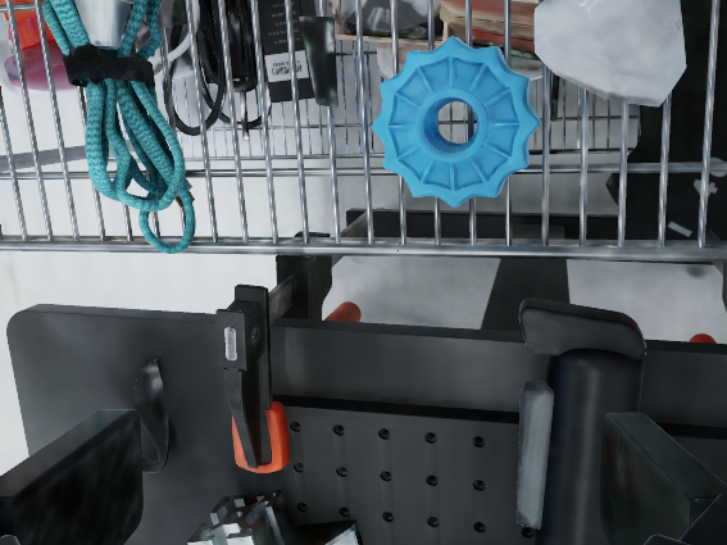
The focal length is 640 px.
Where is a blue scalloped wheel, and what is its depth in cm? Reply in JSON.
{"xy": [436, 78], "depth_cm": 31.0}
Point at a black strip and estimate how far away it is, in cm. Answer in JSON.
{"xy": [150, 405], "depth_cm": 38.3}
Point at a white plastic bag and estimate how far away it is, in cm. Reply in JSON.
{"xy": [635, 9], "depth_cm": 27.7}
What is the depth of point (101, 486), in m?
0.105
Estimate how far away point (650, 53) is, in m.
0.293
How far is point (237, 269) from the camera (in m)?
1.184
